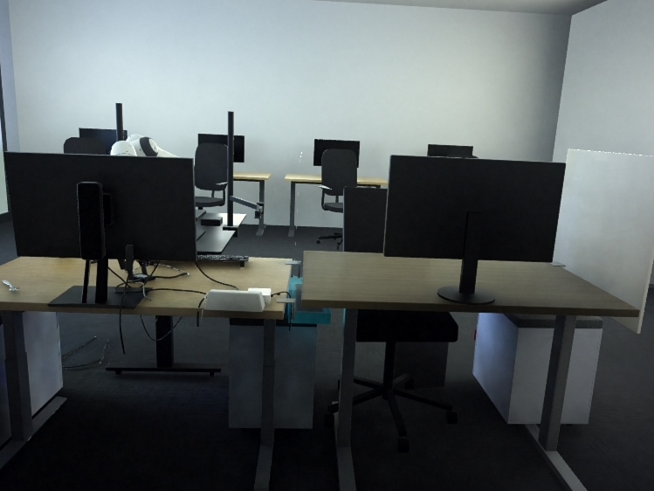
Looking at this photo, what's the depth of the white charging station @ (250, 302)? No need to be exact. Reply in plain English.
1.8m.
Does the gap between the lens and pixel (568, 205) exceed 3m? Reply YES or NO.
NO
Any idea how far the black monitor @ (145, 202) is from the white charging station @ (250, 302)? No need to be exact. Reply in plain English.
About 0.5m apart.
For this image, determine the depth of the black monitor @ (145, 202). No need to be exact. Reply in plain English.
Roughly 1.8m.
Is pixel (184, 159) less than 0.76m away from where the picture was taken? Reply YES or NO.
NO
Work out how far pixel (636, 216) is from the camera's viewpoint. No need to be exact. Reply in plain English.
1.9m.
Who's closer to the camera, pixel (209, 361) or pixel (74, 212)? Reply in plain English.
Closer: pixel (74, 212)
